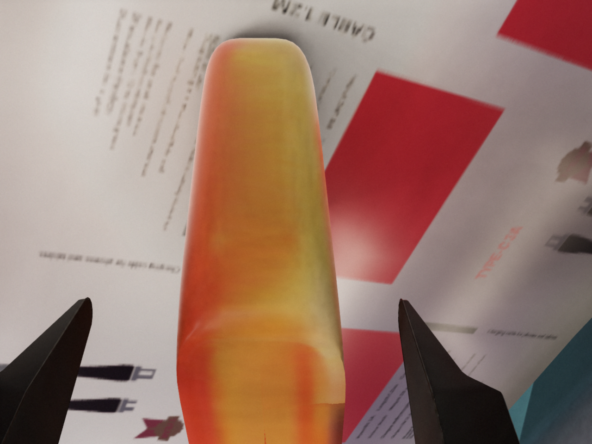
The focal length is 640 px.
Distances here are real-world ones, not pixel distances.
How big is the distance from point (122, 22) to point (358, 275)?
14.3cm

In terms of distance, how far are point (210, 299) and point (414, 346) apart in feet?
0.134

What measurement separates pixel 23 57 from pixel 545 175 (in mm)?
198

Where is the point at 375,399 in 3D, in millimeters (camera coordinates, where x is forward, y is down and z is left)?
(338, 94, -42)

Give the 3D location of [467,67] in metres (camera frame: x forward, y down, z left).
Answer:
(0.218, -0.052, -0.058)

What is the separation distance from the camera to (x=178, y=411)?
29.8cm

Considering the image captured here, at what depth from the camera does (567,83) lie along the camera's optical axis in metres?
0.235

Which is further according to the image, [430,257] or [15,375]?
[430,257]

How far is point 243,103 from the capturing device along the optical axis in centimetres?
15.1

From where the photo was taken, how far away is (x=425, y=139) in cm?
23.3

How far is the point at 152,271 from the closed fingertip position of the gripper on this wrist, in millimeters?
102

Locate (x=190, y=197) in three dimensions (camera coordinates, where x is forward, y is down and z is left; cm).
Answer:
(13.7, -0.5, 2.3)

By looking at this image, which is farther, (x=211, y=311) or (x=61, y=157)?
(x=61, y=157)

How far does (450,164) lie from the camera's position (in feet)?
0.803

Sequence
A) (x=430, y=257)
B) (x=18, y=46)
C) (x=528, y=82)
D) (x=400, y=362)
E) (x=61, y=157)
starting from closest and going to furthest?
(x=18, y=46) < (x=61, y=157) < (x=528, y=82) < (x=430, y=257) < (x=400, y=362)

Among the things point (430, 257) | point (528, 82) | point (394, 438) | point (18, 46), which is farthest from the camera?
point (394, 438)

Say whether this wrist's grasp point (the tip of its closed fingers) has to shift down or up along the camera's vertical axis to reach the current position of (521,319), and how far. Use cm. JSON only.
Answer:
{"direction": "down", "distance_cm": 3.2}

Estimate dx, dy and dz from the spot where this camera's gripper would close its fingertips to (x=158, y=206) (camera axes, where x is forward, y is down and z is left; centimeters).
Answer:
(7.5, -2.3, 3.6)

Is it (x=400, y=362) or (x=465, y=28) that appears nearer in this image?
(x=465, y=28)

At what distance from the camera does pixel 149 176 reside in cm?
21.2

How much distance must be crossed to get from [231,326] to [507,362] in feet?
0.893

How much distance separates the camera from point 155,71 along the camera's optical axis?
18.9 cm

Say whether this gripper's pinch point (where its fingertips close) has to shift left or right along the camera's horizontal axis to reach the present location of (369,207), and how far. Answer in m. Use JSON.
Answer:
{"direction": "right", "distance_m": 0.040}

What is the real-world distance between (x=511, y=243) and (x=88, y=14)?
0.655 ft

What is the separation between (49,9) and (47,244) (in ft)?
0.271

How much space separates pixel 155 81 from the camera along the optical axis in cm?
19.1

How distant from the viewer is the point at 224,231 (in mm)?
122
